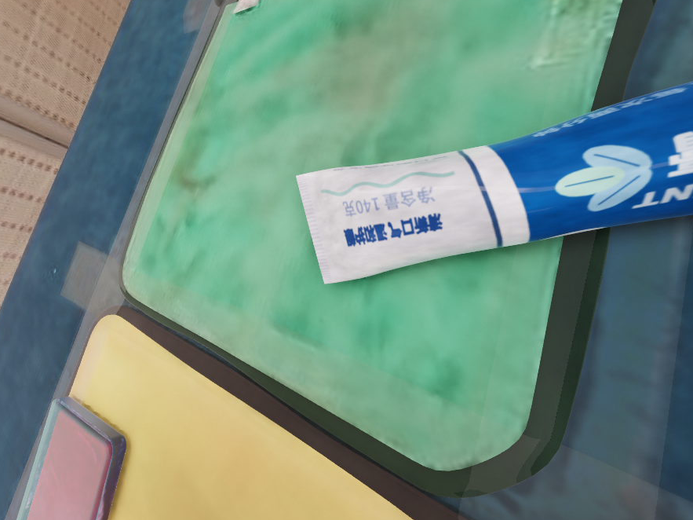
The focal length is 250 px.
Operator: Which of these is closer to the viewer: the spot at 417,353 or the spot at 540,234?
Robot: the spot at 540,234
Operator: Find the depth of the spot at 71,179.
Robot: 10.7 inches
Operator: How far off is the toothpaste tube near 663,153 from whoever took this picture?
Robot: 2.6 inches
